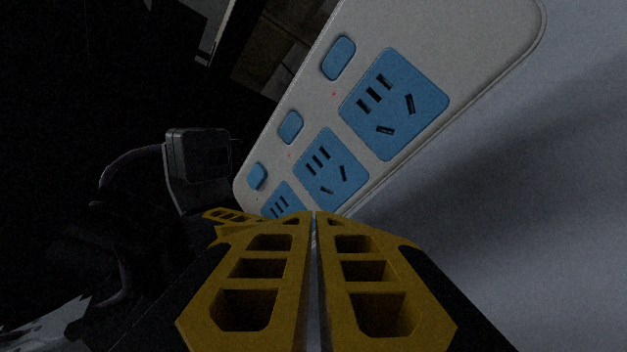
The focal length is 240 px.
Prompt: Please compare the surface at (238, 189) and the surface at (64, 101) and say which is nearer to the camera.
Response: The surface at (238, 189), it seems.

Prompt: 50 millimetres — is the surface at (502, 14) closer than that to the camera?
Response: no

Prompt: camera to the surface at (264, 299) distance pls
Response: Roughly 47 millimetres from the viewpoint.

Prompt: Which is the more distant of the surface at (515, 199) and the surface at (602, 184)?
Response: the surface at (515, 199)

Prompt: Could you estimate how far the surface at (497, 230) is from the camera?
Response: It's about 136 millimetres away.

